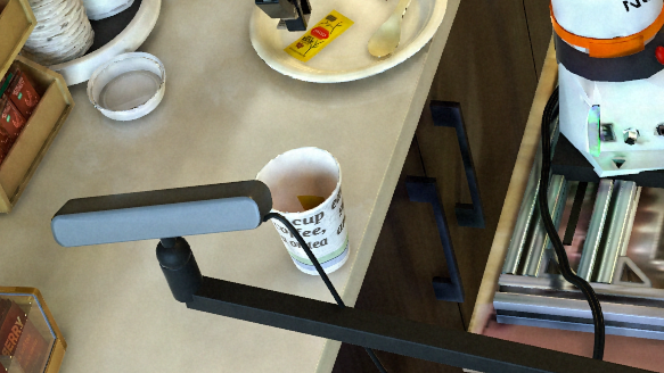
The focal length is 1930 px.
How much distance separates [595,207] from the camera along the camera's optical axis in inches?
77.84

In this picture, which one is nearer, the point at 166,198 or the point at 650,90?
the point at 166,198

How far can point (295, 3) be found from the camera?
6.844 feet

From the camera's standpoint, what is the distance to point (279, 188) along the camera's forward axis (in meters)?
1.93

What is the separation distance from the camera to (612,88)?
193.0 centimetres

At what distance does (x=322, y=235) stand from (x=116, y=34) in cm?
46.0

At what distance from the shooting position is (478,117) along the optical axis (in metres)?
2.41

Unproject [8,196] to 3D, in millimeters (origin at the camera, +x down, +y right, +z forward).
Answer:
(11, -350, 2095)

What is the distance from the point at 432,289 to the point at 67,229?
84.2 cm

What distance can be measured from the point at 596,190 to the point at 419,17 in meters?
0.29

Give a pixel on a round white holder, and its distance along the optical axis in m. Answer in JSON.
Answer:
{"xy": [133, 24], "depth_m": 2.206}

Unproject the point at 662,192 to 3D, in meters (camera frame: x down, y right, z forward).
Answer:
(0.007, 0.347, 2.023)

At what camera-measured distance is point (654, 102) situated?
1.93 metres

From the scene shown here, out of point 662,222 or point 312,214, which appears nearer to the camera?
point 312,214

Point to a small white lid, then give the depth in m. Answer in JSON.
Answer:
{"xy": [142, 86], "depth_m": 2.181}

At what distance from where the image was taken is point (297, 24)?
2.12 meters

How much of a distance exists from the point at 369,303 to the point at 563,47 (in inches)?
13.76

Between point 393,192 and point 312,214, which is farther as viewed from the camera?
point 393,192

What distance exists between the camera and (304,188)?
6.387ft
